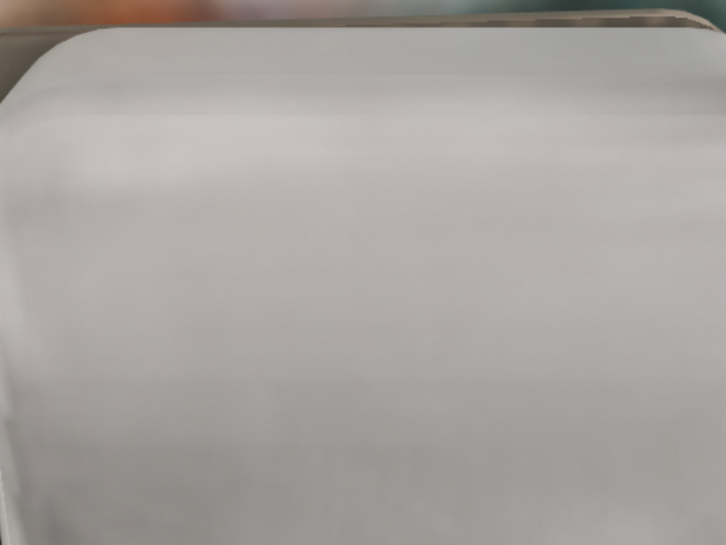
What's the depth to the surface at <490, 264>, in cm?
The surface at <490, 264> sits about 9.7 cm away.
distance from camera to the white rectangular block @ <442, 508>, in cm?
Depth: 10.4 cm.
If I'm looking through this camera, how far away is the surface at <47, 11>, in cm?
About 11.5 cm.
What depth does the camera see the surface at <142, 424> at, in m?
0.102 m or so.
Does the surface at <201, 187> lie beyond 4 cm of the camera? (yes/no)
Yes
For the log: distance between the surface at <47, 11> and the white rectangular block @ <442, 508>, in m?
I get 0.048 m.
